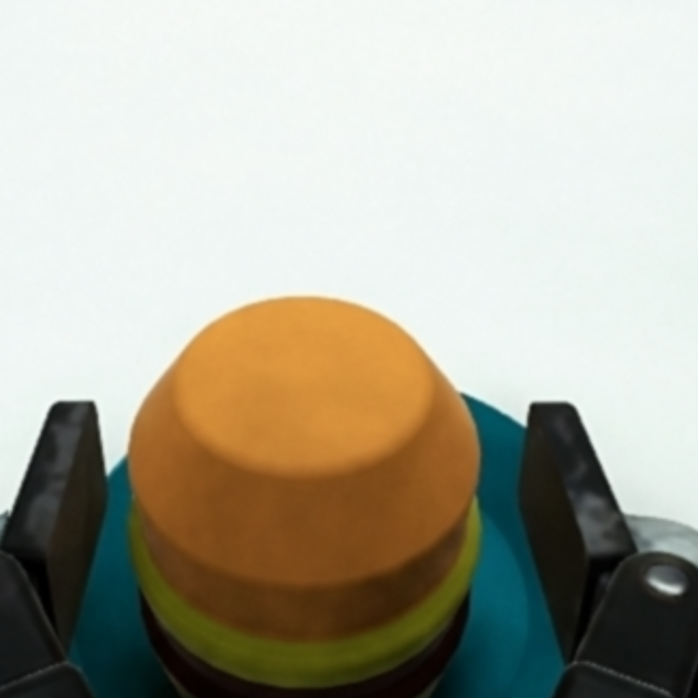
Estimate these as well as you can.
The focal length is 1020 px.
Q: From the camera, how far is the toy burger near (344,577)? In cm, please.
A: About 12.6 cm.
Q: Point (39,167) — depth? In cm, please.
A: About 29.0 cm.
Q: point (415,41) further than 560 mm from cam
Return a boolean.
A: False
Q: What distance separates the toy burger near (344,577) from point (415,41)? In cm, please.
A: About 26.9 cm.
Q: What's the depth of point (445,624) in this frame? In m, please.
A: About 0.145 m.
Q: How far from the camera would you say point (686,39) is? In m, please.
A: About 0.363 m.
